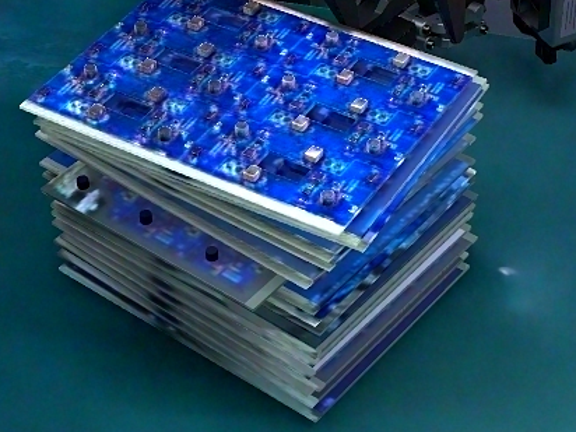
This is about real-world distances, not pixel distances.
the spot at pixel (x=104, y=234)–the spot at pixel (x=311, y=299) distance = 12.6 centimetres.
Euclidean the spot at pixel (x=365, y=368)–the spot at pixel (x=501, y=160) = 17.5 centimetres.
depth reading for the spot at pixel (x=497, y=368) = 72.2 centimetres.
the spot at pixel (x=202, y=271) camera range = 66.3 centimetres.
